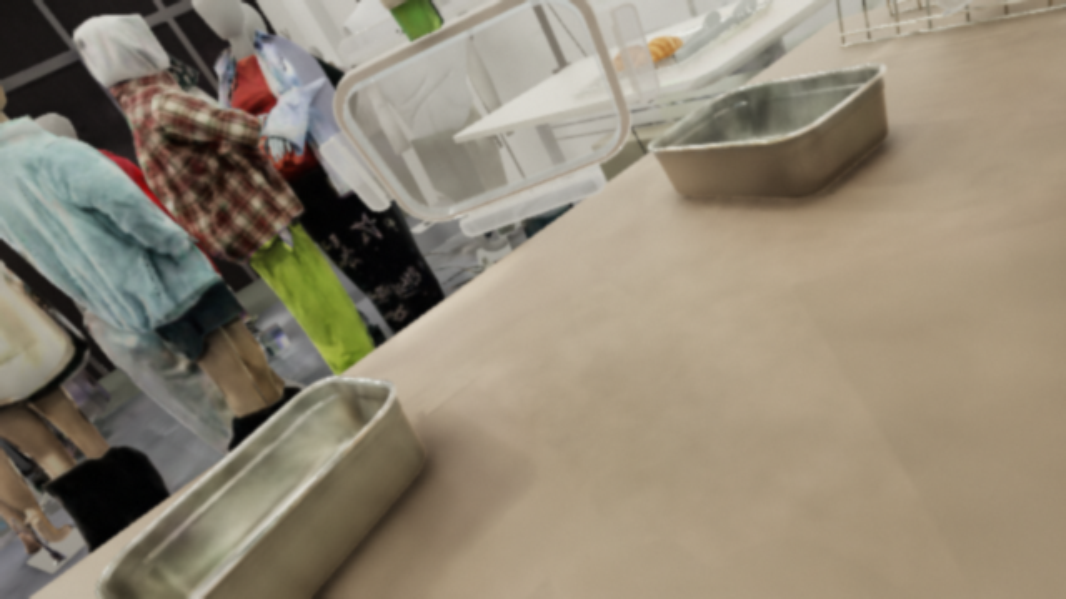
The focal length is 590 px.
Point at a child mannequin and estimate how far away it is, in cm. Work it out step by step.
Position in the image: (232, 138)
Opposite edges: (175, 218), (273, 166)
Apparent size = √((273 − 175)² + (218 − 166)²) = 111 px
Real size ≈ 38.8 cm
Distance from the camera = focal length × real size ÷ apparent size = 590 × 38.8 ÷ 111 = 206.2 cm
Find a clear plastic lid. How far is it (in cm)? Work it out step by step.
Position in the image: (490, 123)
Opposite edges: (335, 118), (631, 118)
Apparent size = 631 − 335 = 296 px
Real size ≈ 20.4 cm
Distance from the camera = focal length × real size ÷ apparent size = 590 × 20.4 ÷ 296 = 40.7 cm
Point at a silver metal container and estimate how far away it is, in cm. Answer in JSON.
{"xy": [790, 125], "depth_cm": 55.7}
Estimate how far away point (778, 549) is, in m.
0.23
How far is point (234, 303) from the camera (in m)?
2.05
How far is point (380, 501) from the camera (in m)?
0.36
